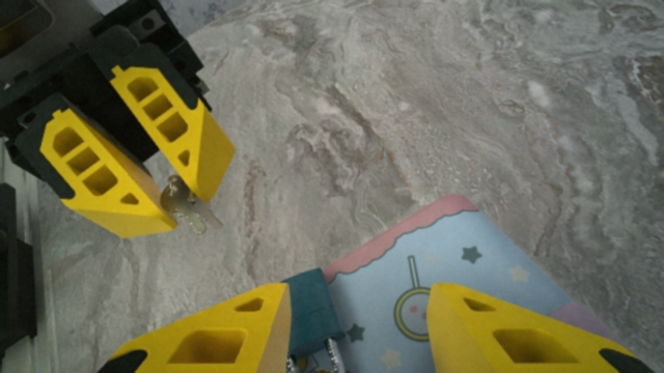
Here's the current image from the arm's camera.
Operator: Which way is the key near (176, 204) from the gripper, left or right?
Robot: Left.
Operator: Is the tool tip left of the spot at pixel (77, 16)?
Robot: No.
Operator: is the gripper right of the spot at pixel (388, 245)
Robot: No.
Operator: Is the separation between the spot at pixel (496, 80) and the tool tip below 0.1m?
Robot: No.
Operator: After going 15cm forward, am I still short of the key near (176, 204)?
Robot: No.
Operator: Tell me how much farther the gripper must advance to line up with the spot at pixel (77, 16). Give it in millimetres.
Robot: Approximately 127mm.
